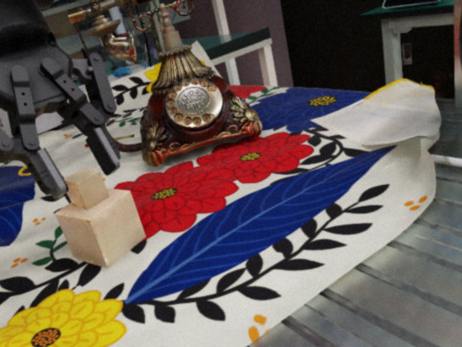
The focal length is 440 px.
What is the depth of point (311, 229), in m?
0.407
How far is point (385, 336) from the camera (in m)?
0.281
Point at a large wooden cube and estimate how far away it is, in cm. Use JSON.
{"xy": [114, 228], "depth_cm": 44.3}
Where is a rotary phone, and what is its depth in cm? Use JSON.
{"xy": [177, 96], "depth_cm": 62.2}
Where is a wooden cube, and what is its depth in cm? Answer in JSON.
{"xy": [87, 193], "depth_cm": 43.7}
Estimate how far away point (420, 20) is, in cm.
130.2
